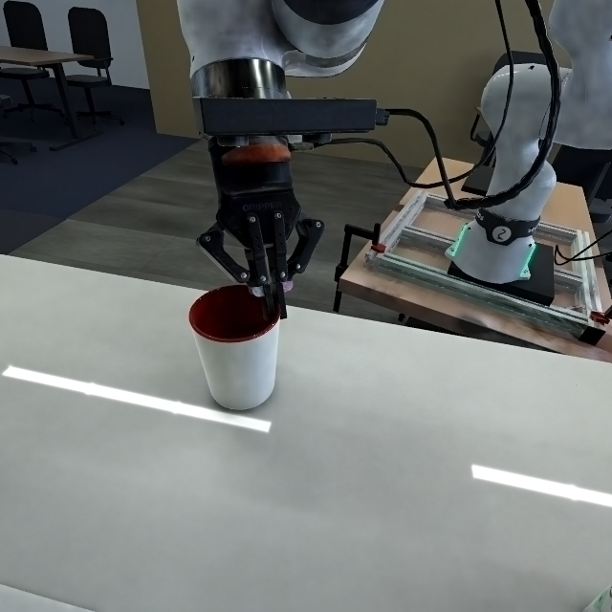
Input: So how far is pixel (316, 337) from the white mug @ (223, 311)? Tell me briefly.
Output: Straight-line distance, pixel (316, 337) to the white mug @ (223, 311): 6.0 inches.
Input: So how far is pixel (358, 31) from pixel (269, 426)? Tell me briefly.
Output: Straight-line distance, pixel (358, 31) to pixel (269, 426): 14.7 inches.
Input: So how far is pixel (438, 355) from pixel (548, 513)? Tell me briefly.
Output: Straight-line distance, pixel (438, 355) to pixel (548, 513): 8.1 inches.
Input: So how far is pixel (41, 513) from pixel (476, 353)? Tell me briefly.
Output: Straight-line distance, pixel (41, 513) to pixel (476, 353): 20.1 inches.
